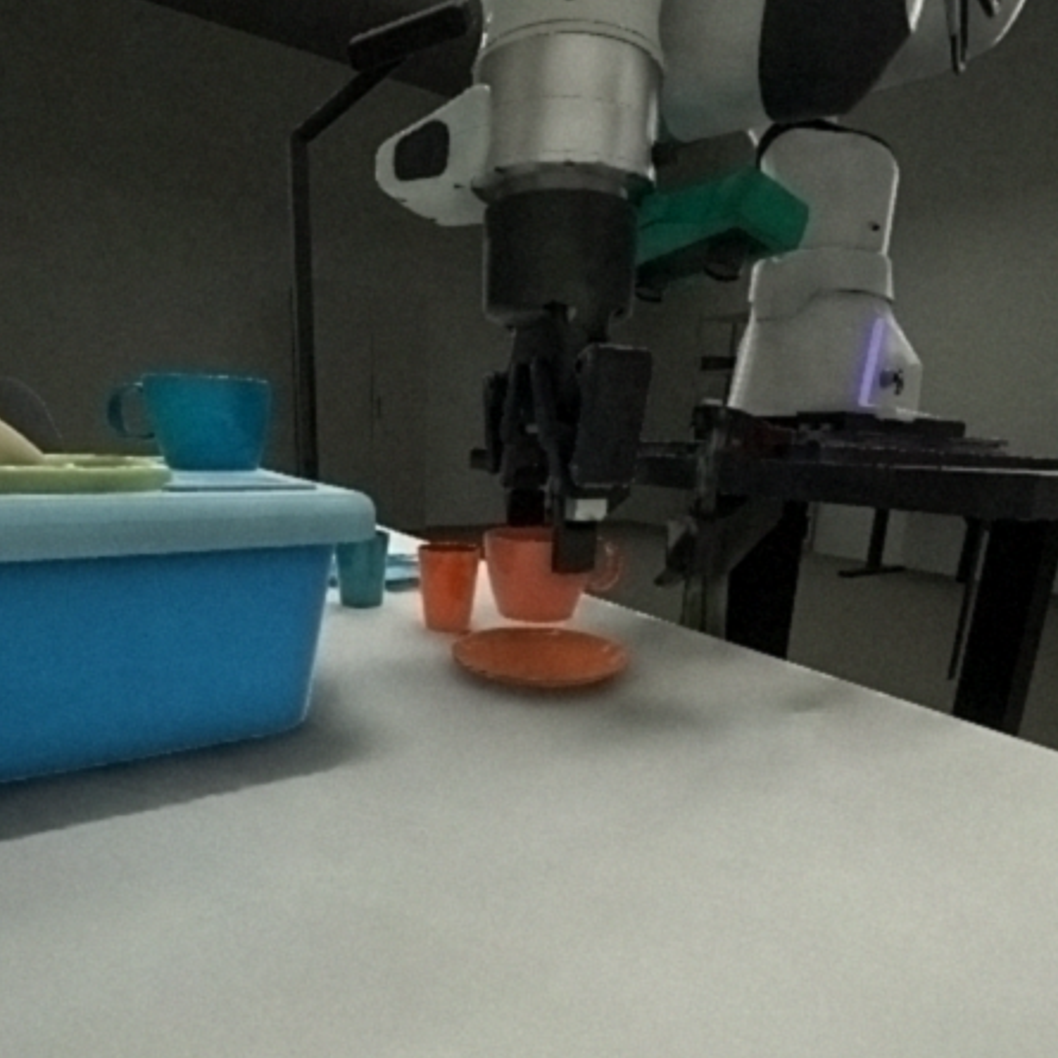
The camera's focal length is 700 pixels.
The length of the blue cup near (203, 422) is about three inches.
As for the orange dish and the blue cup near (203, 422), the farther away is the orange dish.
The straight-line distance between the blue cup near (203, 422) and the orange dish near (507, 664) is eight inches.
